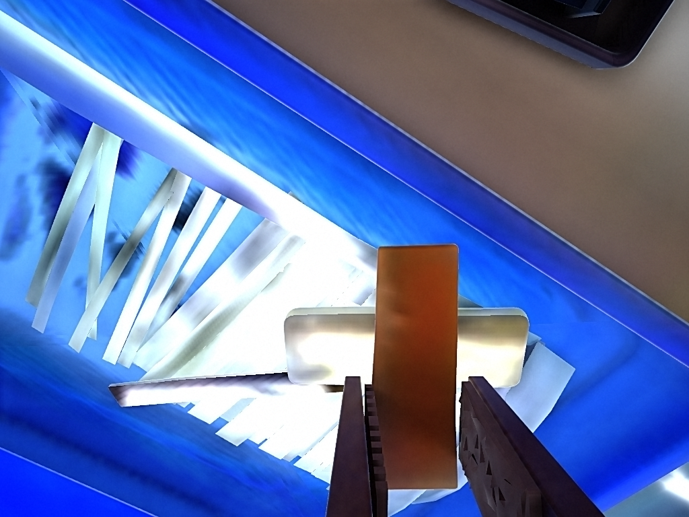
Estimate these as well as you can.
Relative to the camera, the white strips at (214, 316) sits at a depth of 16 cm.
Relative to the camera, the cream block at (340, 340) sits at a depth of 14 cm.
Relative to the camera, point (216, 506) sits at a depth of 24 cm.
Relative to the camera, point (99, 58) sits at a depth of 13 cm.
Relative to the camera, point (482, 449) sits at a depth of 10 cm.
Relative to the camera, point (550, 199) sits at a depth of 15 cm.
